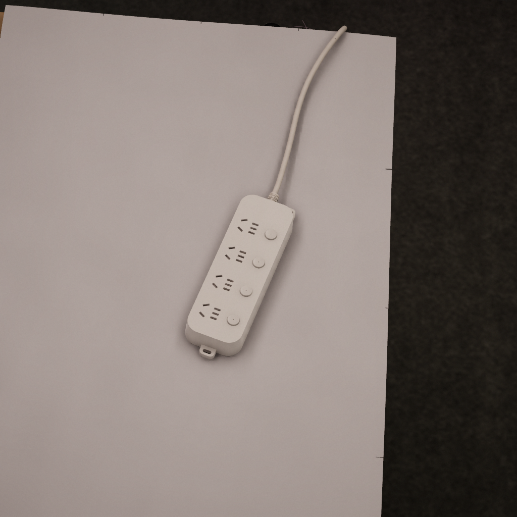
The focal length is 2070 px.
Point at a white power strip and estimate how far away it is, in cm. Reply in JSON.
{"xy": [226, 330], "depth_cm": 238.7}
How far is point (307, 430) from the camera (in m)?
2.36
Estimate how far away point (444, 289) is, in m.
3.22
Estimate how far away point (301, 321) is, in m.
2.44
